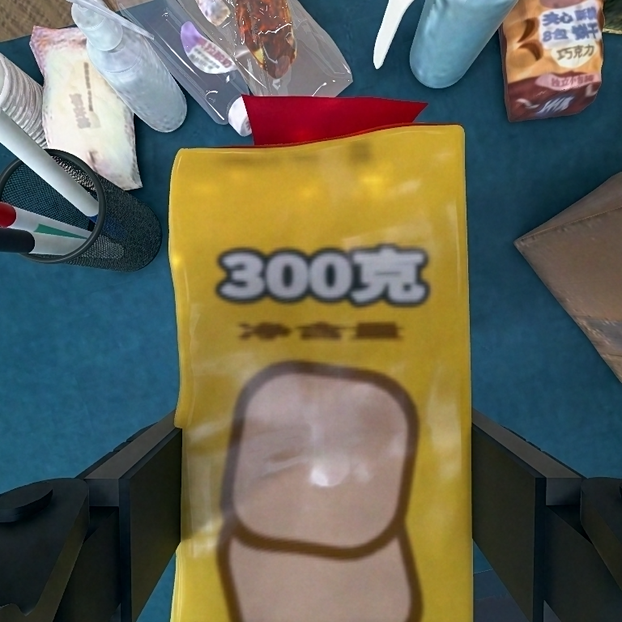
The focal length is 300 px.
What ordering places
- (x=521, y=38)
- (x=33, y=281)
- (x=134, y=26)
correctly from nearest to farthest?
(x=134, y=26)
(x=521, y=38)
(x=33, y=281)

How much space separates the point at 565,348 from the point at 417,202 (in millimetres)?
375

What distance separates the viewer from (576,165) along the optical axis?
322mm

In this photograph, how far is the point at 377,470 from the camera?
61 mm

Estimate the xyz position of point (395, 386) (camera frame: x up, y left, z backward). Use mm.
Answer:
(-15, -17, -61)

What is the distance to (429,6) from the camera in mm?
254

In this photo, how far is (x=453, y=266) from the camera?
6.0 centimetres

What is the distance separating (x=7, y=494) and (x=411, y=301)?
0.07 metres

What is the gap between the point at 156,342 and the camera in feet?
1.09

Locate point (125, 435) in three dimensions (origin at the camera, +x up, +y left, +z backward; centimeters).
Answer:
(-14.0, 21.0, -33.6)

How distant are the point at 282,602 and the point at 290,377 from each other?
45mm

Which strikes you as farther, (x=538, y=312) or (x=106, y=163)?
(x=538, y=312)

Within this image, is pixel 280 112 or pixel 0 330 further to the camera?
pixel 0 330

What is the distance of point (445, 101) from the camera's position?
1.061 feet

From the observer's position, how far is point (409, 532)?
2.39 inches

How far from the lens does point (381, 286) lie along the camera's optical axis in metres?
0.06

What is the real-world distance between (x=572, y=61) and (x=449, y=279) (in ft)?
1.23
